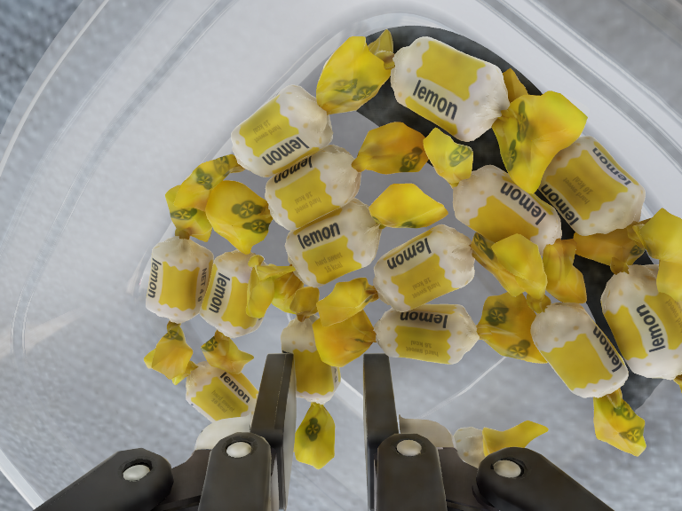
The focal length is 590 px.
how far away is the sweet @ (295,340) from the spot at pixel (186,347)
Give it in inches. roughly 1.3 inches
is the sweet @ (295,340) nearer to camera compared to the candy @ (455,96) no
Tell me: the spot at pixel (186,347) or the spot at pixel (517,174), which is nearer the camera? the spot at pixel (517,174)
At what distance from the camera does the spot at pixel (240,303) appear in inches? roughly 6.2 inches
